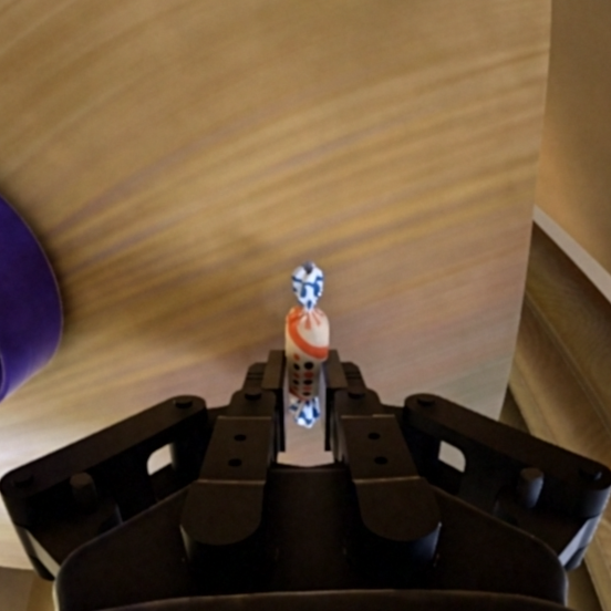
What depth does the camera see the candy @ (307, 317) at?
Depth: 13.5 cm.

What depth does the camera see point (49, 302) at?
Roughly 15.3 cm.

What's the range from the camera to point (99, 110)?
Somewhere near 11.9 cm.

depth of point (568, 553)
6.3 cm or so.

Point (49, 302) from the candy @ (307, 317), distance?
About 10.6 cm apart.

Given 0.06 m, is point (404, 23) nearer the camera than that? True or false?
False.

